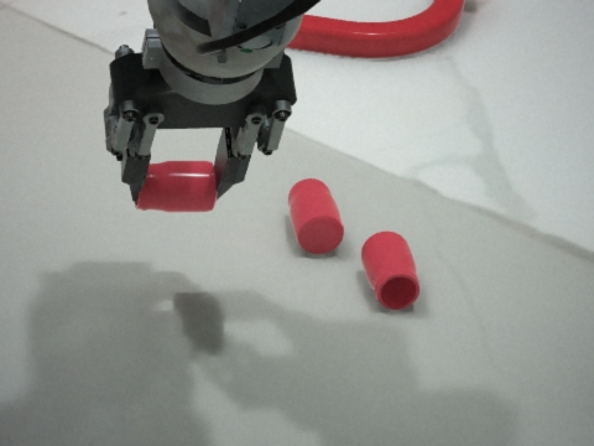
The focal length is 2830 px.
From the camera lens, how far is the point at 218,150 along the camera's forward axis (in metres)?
1.50

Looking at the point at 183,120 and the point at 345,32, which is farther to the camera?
the point at 345,32

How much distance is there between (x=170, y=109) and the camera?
4.647ft

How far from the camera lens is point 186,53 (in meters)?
1.33

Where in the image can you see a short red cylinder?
(183, 181)

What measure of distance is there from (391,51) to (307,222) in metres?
0.24

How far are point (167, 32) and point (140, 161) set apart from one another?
0.471ft

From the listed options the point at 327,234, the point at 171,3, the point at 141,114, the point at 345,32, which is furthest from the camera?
the point at 345,32

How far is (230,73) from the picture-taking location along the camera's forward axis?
4.431 ft

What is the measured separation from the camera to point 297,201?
5.225 ft

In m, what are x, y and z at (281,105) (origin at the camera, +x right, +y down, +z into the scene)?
(-0.008, -0.058, 1.417)

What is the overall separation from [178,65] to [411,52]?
442 mm

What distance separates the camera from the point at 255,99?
141.8 centimetres

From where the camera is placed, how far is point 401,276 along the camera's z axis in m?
1.54

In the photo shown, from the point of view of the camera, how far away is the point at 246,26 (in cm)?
126.8

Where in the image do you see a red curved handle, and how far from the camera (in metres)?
(322, 35), 1.773 metres

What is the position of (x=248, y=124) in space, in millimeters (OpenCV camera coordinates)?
(-25, -50, 1426)

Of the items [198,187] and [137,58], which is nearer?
[137,58]

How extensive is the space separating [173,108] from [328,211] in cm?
18.8
